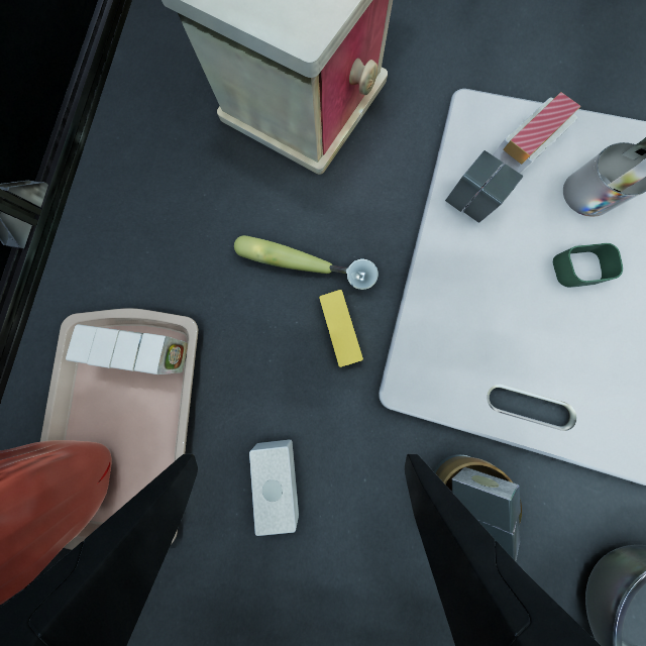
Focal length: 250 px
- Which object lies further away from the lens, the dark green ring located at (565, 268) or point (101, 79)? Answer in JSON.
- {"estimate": "point (101, 79)"}
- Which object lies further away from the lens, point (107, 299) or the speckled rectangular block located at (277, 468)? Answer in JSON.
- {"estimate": "point (107, 299)"}
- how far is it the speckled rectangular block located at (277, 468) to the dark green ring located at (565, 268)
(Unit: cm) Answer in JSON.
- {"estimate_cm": 33}
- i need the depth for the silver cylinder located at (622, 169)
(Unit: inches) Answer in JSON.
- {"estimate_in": 10}
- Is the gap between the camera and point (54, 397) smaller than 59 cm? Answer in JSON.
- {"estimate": true}
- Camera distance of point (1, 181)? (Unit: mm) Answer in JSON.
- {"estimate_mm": 253}
